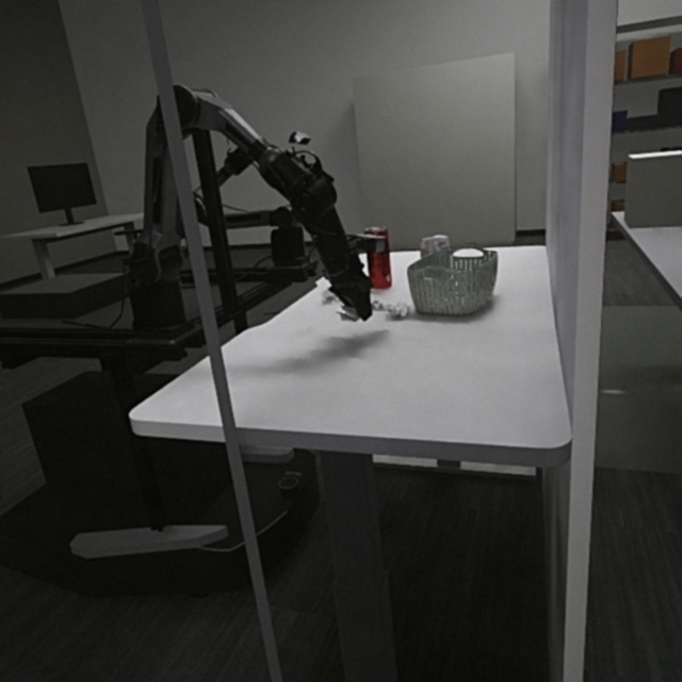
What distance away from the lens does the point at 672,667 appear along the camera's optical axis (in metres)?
1.13

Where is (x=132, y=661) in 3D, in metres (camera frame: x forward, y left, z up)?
(1.281, 0.488, -0.750)

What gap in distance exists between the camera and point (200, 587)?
1380 mm

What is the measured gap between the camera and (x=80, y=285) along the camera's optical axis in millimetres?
1467

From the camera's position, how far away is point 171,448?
141.1 cm

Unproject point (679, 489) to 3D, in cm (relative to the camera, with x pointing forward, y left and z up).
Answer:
(166.8, -103.3, -45.4)

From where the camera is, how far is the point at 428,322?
1.06 m

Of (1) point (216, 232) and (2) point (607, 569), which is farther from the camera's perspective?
(2) point (607, 569)

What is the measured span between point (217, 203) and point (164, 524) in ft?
2.59

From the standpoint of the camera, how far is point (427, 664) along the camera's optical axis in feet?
3.92

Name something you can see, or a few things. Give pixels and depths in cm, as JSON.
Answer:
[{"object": "green basket", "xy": [449, 299], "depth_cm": 105.5}]

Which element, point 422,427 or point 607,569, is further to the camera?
point 607,569

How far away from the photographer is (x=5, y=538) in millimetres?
1500

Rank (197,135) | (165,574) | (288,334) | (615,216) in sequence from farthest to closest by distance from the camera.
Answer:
1. (615,216)
2. (165,574)
3. (197,135)
4. (288,334)

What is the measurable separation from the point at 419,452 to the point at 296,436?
0.16 metres

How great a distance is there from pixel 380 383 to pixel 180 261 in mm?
487

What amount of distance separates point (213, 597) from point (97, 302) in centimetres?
84.5

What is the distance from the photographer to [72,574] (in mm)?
1407
